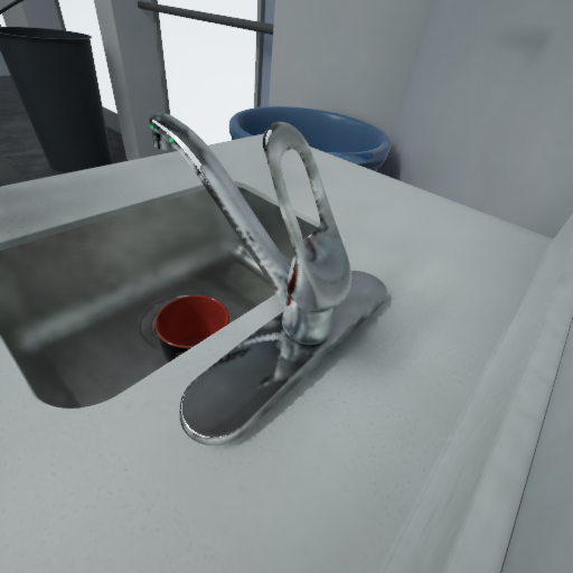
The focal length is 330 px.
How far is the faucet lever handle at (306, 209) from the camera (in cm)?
21.7
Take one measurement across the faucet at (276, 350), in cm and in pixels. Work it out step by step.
True size: about 5.6 cm
Edges: (258, 330), (303, 378)
Size in pixels = sqrt((303 - 258)^2 + (378 - 330)^2) = 66 px
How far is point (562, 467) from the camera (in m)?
0.115
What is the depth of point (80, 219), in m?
0.422
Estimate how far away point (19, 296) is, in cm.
42.0
